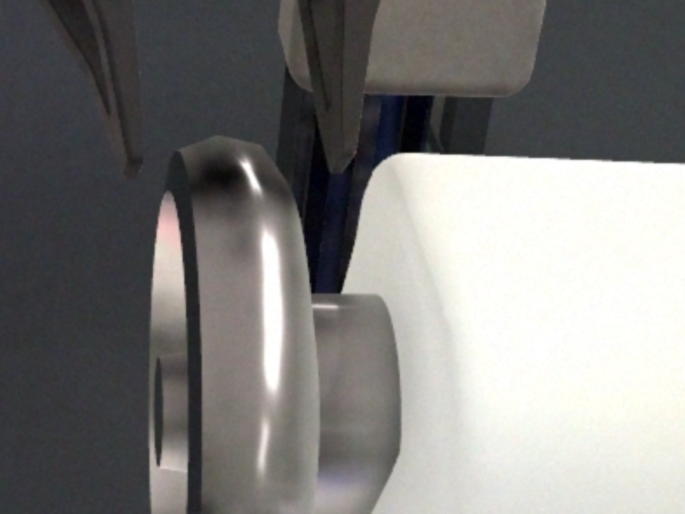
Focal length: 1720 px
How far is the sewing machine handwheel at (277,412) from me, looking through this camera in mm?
370 mm
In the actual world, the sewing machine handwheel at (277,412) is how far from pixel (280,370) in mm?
9 mm
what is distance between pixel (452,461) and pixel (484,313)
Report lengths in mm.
34 mm
